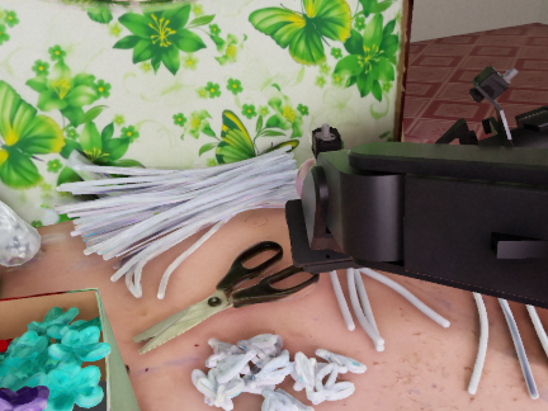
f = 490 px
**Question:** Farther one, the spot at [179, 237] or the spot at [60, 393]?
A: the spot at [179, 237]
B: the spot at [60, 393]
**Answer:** A

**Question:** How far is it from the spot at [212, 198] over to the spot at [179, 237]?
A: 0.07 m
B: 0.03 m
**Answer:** A

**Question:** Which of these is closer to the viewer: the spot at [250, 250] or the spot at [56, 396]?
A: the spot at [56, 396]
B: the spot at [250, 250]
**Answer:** A

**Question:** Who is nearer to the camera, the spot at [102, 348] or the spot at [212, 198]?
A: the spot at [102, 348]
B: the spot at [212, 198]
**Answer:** A

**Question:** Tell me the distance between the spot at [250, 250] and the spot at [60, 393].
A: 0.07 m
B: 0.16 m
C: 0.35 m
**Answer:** C

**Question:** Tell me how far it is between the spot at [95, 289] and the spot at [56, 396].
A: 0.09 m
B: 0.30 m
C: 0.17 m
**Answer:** A

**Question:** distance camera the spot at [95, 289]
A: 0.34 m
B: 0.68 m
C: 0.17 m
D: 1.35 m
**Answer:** A

